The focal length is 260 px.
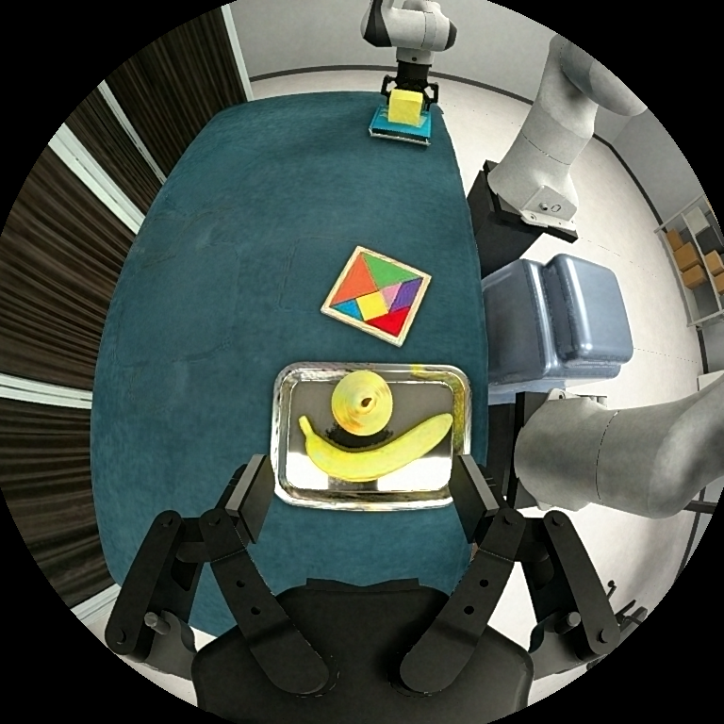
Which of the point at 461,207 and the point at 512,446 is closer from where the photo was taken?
the point at 512,446

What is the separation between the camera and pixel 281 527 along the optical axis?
301 millimetres

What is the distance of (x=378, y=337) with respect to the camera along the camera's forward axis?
13.94 inches

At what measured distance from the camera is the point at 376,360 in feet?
1.14

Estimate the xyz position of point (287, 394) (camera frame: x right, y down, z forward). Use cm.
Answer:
(-9.6, 4.2, 33.2)

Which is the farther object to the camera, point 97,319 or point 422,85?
point 97,319

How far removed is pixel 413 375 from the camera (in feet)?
1.10

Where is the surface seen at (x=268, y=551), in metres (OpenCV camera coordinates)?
(-0.134, 0.270, 0.293)

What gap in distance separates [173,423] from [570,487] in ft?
1.76

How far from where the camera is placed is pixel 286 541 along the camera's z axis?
0.30m

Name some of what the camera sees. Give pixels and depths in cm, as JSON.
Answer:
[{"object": "yellow banana", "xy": [353, 469], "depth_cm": 28.6}, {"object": "orange triangle tile", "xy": [361, 281], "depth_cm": 36.1}, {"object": "blue box", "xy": [408, 130], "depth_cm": 42.4}, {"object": "yellow pear", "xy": [358, 401], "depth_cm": 23.3}, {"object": "tangram board", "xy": [365, 327], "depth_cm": 34.8}, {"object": "red triangle tile", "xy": [391, 321], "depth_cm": 35.0}]

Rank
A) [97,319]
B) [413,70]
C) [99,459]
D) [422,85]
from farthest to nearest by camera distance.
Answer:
[97,319] > [422,85] > [413,70] > [99,459]

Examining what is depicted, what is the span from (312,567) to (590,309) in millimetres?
616

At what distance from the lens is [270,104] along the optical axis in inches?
19.72

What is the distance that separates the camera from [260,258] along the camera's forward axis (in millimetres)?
378

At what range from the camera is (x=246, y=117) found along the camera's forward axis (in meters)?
0.48

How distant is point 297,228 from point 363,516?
0.45 metres

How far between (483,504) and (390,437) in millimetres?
253
